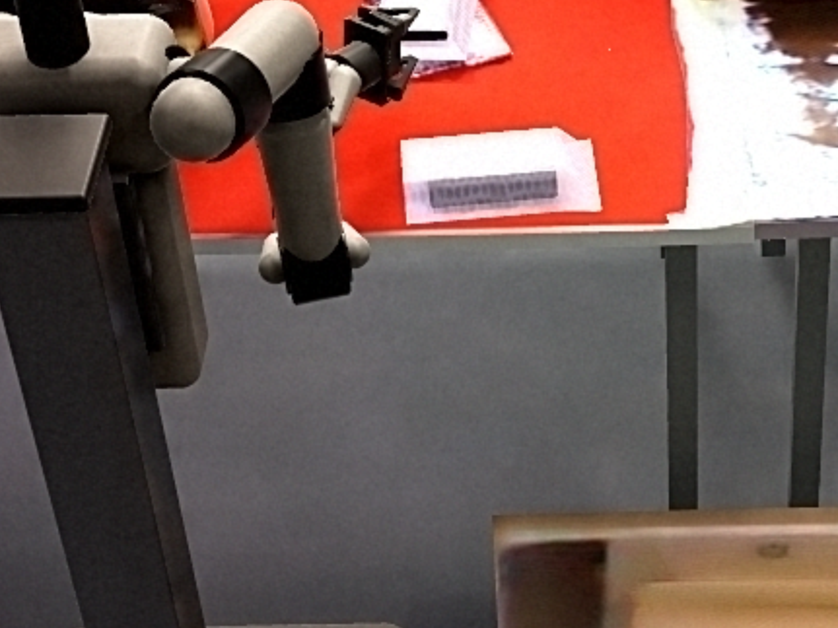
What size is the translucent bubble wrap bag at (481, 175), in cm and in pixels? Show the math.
True span ≈ 24.1 cm
Endpoints: (402, 182), (594, 167)
Span in the image = √((594 - 402)² + (182 - 167)²) = 193 px
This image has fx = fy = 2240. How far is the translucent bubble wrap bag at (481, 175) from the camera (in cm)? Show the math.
Depth = focal length × true span / span in the image = 2240 × 24.1 / 193 = 279.7 cm
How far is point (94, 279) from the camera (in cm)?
206.2
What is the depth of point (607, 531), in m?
2.934
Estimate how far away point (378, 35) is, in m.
2.693
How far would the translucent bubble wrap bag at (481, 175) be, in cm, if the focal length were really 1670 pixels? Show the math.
Depth = focal length × true span / span in the image = 1670 × 24.1 / 193 = 208.5 cm
